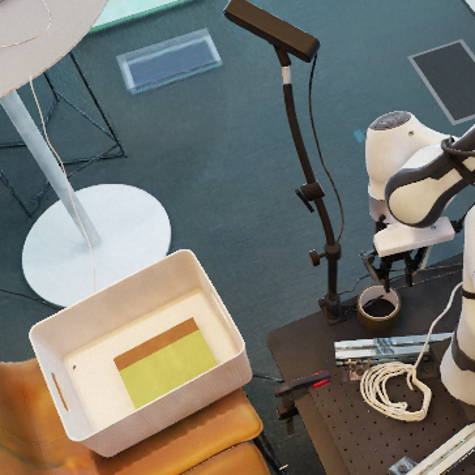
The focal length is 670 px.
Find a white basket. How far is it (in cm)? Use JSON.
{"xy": [170, 302], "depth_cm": 154.6}
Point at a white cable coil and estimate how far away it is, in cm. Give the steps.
Position in the image: (426, 389)
Endpoints: (389, 416), (402, 363)
Size in pixels = sqrt((402 - 389)^2 + (416 - 363)^2) = 55 px
Real size ≈ 11.0 cm
Depth = focal length * real size / size in pixels = 670 * 11.0 / 55 = 134.0 cm
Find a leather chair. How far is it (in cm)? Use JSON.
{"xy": [35, 467], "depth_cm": 135.3}
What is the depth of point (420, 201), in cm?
101.5
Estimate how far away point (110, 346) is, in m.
1.524
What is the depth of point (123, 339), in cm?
152.7
